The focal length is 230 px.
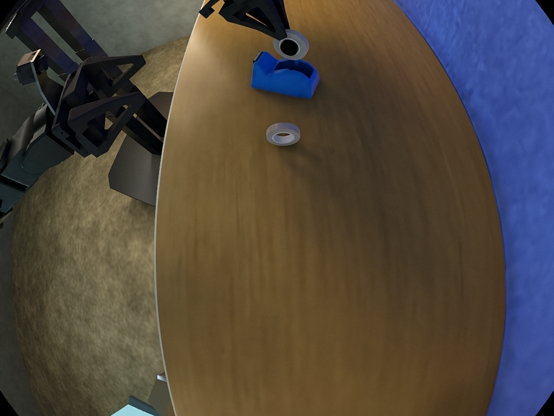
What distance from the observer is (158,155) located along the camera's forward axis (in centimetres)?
96.1

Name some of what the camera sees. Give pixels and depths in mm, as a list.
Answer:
- blue tape dispenser (306, 80): 303 mm
- white tape roll (292, 128): 277 mm

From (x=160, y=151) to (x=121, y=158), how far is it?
0.30m

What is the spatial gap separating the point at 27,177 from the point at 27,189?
49 millimetres

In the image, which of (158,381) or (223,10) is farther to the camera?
(158,381)

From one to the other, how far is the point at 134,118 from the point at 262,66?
671 millimetres

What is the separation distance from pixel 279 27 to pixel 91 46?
2.134 feet

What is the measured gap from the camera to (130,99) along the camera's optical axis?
6.90 inches

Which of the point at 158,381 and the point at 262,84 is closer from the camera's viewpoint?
the point at 262,84

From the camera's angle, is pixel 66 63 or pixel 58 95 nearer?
pixel 58 95

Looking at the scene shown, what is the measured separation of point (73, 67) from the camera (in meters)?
0.38

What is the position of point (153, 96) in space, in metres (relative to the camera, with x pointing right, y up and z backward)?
(-0.703, 0.635, -1.068)

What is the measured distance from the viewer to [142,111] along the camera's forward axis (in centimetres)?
75.1

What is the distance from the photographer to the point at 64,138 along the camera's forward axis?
157mm

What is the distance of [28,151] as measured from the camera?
0.473 ft

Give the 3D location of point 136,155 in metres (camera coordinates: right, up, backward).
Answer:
(-0.708, 0.266, -0.983)

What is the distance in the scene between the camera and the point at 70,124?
0.14 meters

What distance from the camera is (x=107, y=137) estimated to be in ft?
0.63
